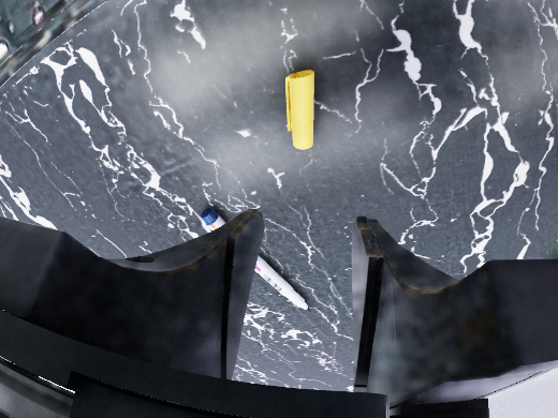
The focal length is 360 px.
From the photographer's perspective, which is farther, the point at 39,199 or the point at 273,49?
the point at 39,199

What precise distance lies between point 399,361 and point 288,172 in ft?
0.504

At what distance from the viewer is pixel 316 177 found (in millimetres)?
212

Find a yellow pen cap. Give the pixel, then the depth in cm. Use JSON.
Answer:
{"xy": [300, 115], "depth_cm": 17.2}

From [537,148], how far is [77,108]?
28.9cm

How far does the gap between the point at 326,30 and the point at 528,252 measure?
24.4 cm

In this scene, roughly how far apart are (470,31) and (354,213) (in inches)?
5.23

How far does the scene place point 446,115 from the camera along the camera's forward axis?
0.175 m

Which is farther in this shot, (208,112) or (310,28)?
(208,112)

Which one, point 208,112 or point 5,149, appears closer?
point 208,112

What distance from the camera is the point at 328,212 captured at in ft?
0.757

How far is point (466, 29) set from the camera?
0.463 feet

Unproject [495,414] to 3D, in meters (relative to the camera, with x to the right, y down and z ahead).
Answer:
(0.363, 0.381, 0.483)

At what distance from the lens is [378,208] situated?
225 millimetres

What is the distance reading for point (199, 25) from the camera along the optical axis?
15.5 cm

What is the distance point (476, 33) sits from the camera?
0.141 m

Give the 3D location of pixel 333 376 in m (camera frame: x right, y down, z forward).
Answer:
(0.064, 0.221, 0.430)

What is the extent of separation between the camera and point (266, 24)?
153mm
